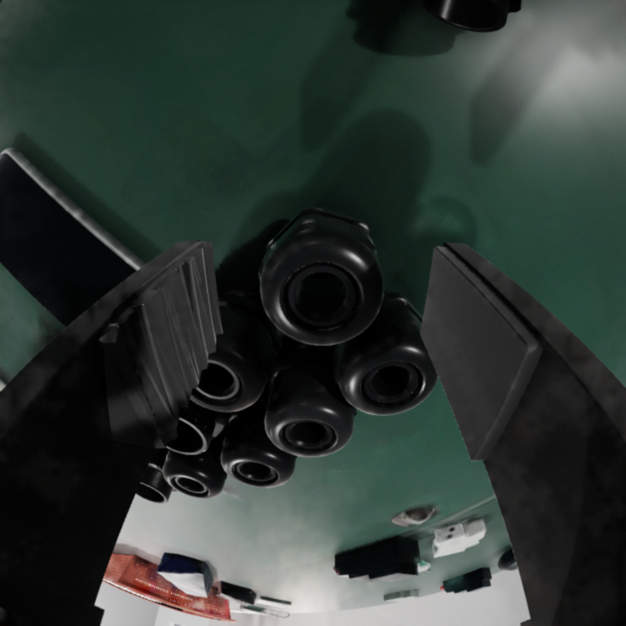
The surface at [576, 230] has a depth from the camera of 118mm.
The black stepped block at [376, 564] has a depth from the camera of 276mm.
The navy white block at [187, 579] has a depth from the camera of 393mm.
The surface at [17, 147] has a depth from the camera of 102mm.
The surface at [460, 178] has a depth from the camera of 113mm.
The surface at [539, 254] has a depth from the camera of 127mm.
